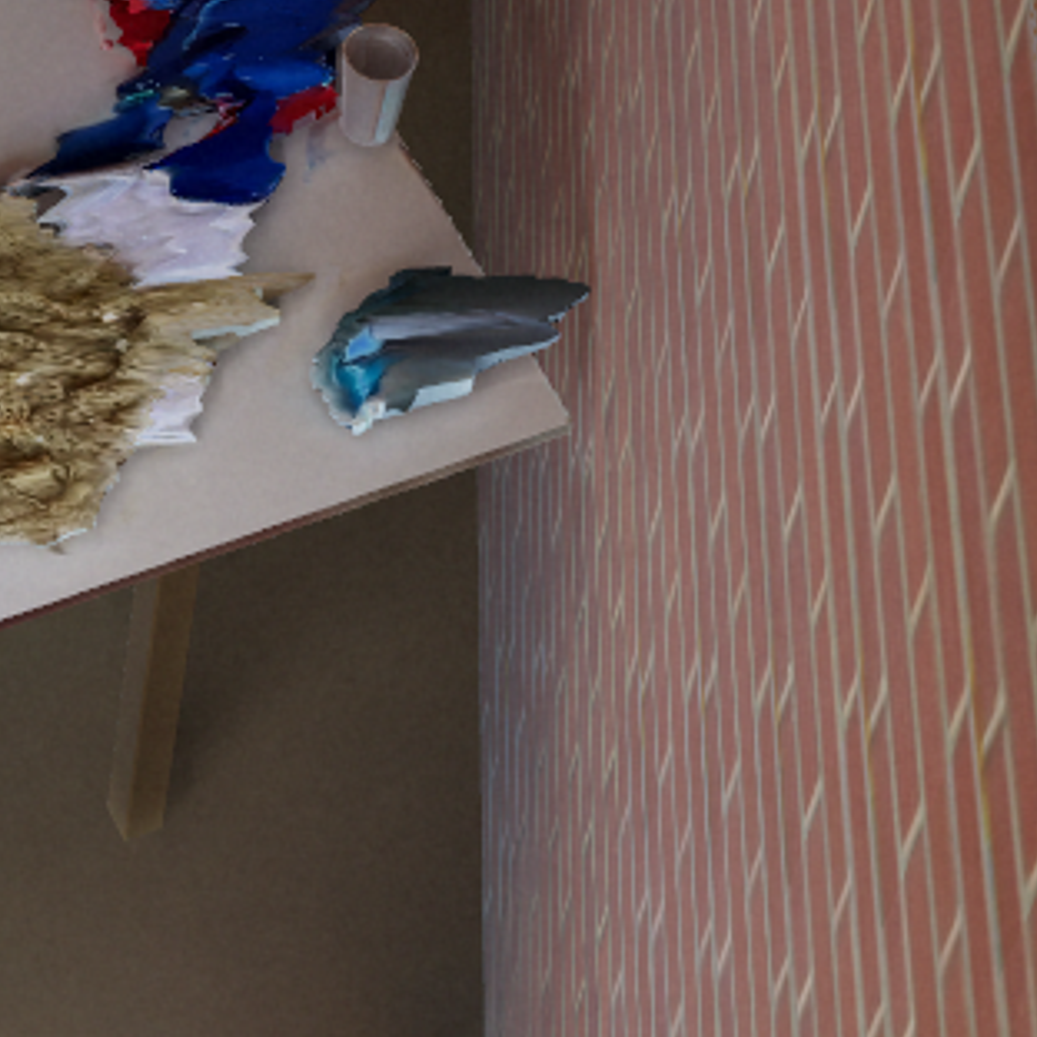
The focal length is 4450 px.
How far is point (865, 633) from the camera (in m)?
2.97
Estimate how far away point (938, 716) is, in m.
2.73
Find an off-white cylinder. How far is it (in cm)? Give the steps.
Pixel: (373, 124)
Opposite edges: (380, 24), (380, 142)
Span in the image = 142 - 24 = 118 px
Actual span: about 12.4 cm
Depth = focal length * actual span / span in the image = 4450 * 12.4 / 118 = 467.6 cm
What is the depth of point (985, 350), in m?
2.68
